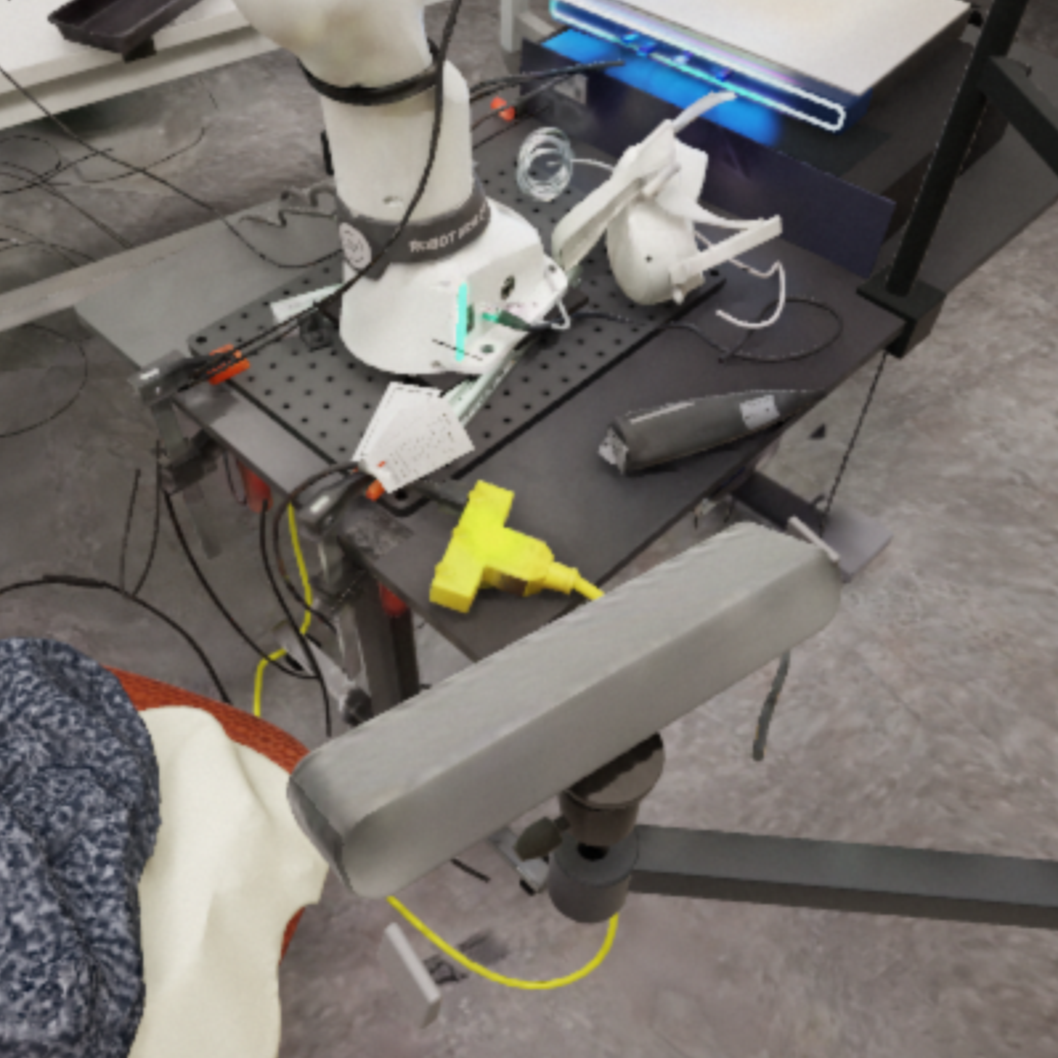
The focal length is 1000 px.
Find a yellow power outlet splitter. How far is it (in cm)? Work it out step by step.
Location: (531, 563)
Opposite edges: (453, 538), (569, 590)
Span in pixels = sqrt((569 - 453)^2 + (590 - 538)^2) = 127 px
True span: about 9.9 cm
Depth = focal length * true span / span in pixels = 1000 * 9.9 / 127 = 78.0 cm
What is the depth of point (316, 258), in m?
1.046
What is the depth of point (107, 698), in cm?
90.2
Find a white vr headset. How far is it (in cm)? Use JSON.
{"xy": [640, 213], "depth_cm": 91.8}
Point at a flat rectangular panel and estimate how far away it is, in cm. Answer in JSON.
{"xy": [722, 9], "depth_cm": 112.2}
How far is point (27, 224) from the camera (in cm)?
235.0
